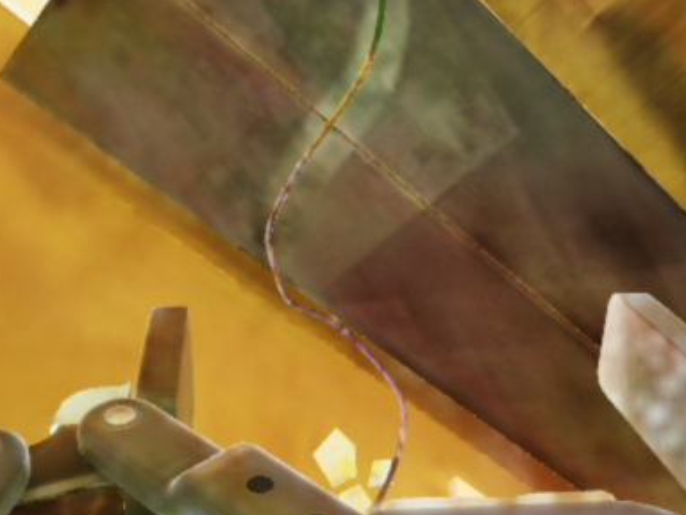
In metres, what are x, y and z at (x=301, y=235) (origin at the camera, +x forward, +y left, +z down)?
(0.857, 0.046, -0.024)

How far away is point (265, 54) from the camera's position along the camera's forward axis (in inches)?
29.29

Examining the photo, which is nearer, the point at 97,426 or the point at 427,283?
the point at 97,426

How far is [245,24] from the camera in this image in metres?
0.73

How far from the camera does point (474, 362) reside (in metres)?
0.97

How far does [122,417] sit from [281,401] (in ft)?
2.75

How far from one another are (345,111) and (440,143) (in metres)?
0.10

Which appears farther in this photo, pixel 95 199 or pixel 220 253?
pixel 220 253

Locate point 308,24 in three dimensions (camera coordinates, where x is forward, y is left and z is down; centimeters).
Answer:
(73.1, 3.3, -21.3)

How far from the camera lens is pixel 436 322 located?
36.86 inches

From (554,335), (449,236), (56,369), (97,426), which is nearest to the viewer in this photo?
(97,426)

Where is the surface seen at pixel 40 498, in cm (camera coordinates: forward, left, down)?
(10.1, 4.0, 3.2)

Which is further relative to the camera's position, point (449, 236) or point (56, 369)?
point (449, 236)

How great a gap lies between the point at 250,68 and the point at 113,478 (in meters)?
0.68

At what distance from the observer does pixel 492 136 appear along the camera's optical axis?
80.6 cm

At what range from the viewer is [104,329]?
2.543 ft

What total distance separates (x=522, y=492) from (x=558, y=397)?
0.35 meters

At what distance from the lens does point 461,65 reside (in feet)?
2.50

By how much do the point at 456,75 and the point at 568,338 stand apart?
369 millimetres

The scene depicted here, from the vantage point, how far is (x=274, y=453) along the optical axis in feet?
2.81

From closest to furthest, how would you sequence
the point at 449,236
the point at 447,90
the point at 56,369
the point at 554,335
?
the point at 56,369, the point at 447,90, the point at 449,236, the point at 554,335

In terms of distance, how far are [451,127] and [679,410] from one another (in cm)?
67.9

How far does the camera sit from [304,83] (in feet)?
2.50
